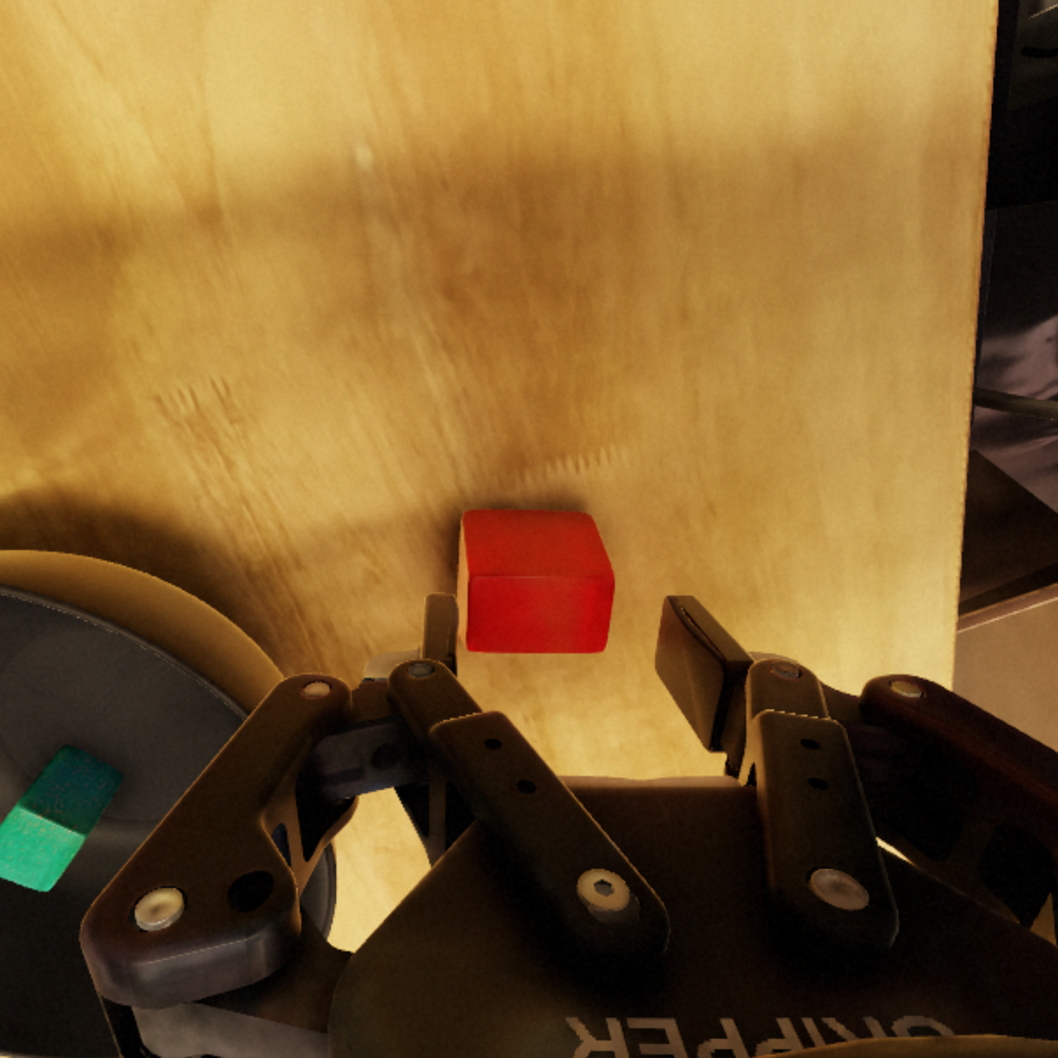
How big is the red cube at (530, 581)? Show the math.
True size ~ 4.6 cm
Edges: (457, 581), (614, 581)
Size in pixels = 614 - 457 = 157 px
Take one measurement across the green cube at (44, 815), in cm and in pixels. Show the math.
True size ~ 2.3 cm
Edges: (20, 799), (83, 843)
Size in pixels = sqrt((83 - 20)**2 + (843 - 799)**2) = 77 px
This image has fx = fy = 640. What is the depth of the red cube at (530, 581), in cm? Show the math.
Depth = focal length * true size / size in pixels = 640 * 4.6 / 157 = 18.8 cm
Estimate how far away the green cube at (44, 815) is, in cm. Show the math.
Depth = focal length * true size / size in pixels = 640 * 2.3 / 77 = 19.1 cm
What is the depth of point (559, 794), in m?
0.083
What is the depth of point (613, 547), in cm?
20.2
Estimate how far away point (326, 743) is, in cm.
11.1
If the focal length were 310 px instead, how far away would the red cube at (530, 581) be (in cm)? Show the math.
Depth = focal length * true size / size in pixels = 310 * 4.6 / 157 = 9.1 cm
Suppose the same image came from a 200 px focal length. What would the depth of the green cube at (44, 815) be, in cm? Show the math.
Depth = focal length * true size / size in pixels = 200 * 2.3 / 77 = 6.0 cm
